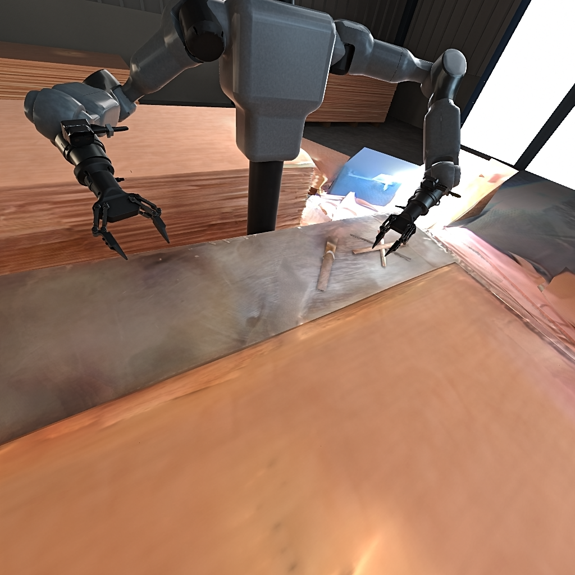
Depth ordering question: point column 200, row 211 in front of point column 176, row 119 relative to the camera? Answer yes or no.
yes
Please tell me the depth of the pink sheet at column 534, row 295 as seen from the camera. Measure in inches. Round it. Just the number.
68
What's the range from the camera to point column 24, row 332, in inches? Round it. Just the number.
23
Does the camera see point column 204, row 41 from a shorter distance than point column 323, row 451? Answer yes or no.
no
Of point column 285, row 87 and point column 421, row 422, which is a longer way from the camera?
point column 285, row 87
